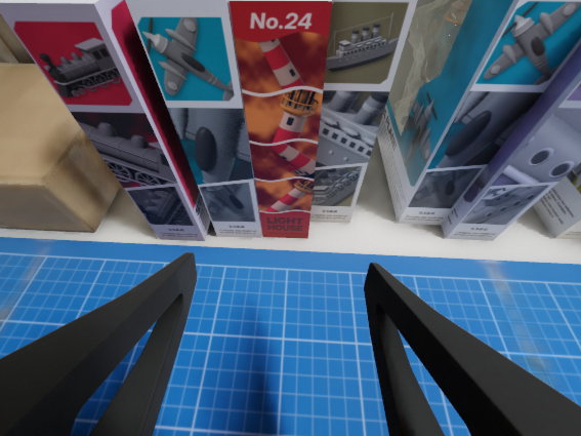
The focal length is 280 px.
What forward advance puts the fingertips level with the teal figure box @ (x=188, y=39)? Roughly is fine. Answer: 5 centimeters
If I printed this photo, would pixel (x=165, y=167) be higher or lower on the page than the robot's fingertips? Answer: higher
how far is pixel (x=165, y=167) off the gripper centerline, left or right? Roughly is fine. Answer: 7 centimeters left
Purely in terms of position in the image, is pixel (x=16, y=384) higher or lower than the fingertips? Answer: lower
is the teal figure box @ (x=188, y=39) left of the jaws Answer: yes
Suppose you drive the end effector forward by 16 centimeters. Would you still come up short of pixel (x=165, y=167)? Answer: no
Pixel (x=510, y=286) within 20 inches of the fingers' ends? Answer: yes
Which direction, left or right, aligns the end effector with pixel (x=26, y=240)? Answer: left
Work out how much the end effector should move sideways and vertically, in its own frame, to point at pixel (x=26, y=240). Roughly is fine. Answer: 22 centimeters left; 8 centimeters down
